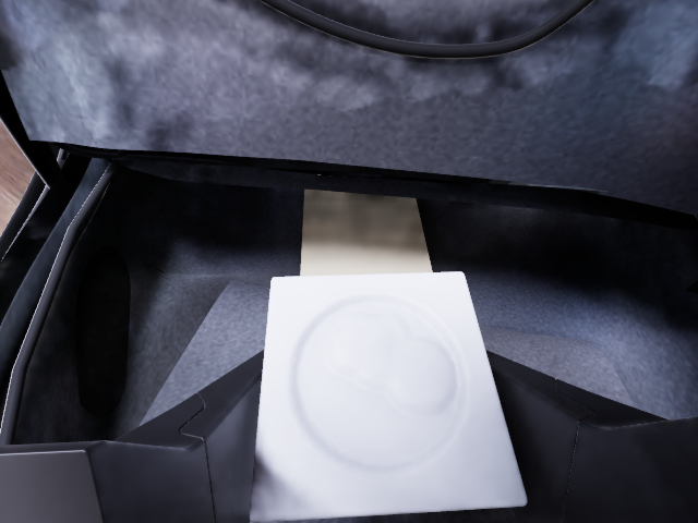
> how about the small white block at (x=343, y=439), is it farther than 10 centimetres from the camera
no
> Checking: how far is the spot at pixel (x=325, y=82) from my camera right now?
11.6 centimetres
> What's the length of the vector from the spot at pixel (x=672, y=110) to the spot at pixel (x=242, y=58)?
14.3 centimetres
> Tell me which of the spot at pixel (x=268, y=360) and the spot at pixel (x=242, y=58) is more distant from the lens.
the spot at pixel (x=242, y=58)
